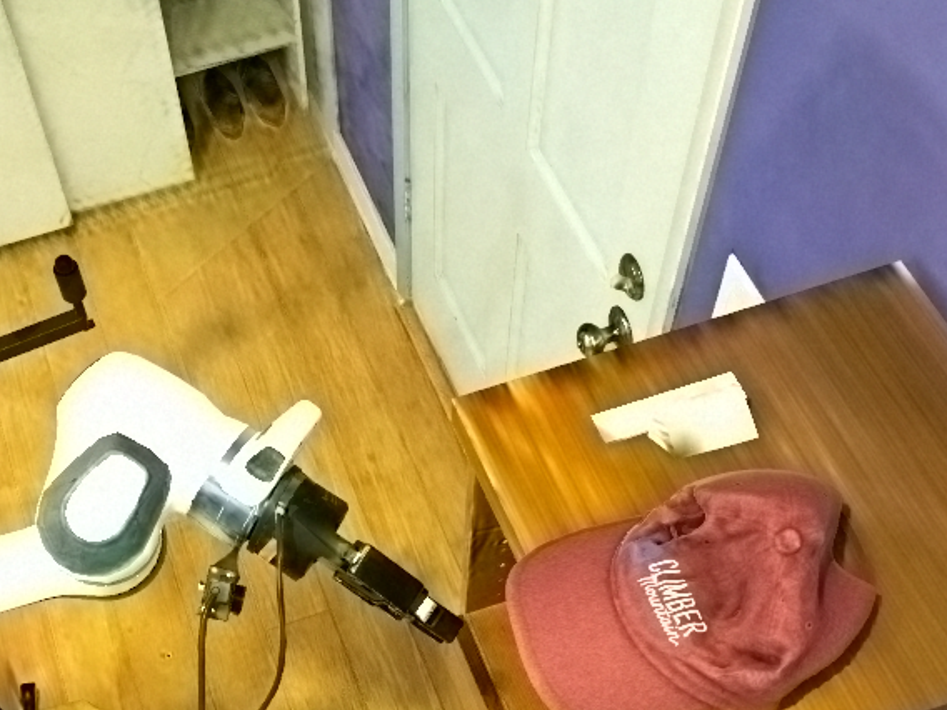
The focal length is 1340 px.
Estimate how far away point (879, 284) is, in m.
1.13
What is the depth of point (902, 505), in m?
1.02
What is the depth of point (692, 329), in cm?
111.7
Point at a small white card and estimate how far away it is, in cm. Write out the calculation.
Position in the image: (722, 417)
Edge pixels: (652, 439), (748, 409)
Size in pixels = sqrt((748 - 652)^2 + (439 - 409)^2) = 101 px
Real size ≈ 7.6 cm
Distance from the camera = focal length * real size / size in pixels = 1340 * 7.6 / 101 = 100.8 cm
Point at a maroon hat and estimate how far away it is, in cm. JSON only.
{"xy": [614, 657], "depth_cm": 94.2}
